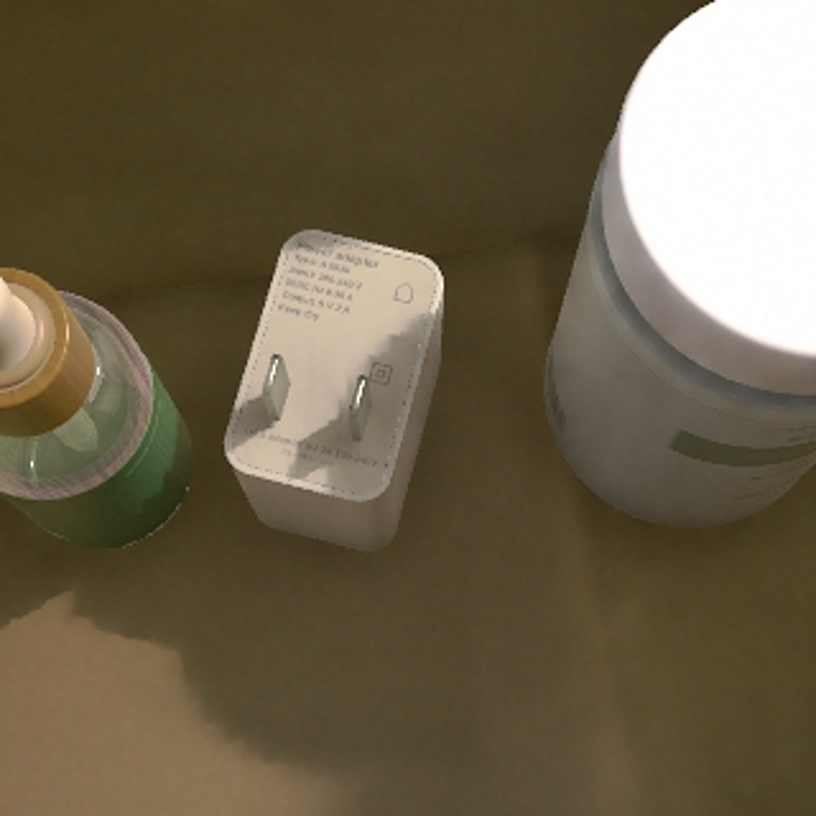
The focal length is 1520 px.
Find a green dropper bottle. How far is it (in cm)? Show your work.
Pixel: (138, 467)
Edges: (1, 494), (155, 372)
Size in the image = sqrt((155 - 1)**2 + (494 - 372)**2) = 196 px
Actual size ~ 2.9 cm
Depth = focal length * actual size / size in the image = 1520 * 2.9 / 196 = 22.5 cm
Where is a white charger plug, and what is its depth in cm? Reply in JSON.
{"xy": [291, 455], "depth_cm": 22.8}
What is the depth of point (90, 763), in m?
0.258
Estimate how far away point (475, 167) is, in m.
0.253
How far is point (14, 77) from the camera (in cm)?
20.8
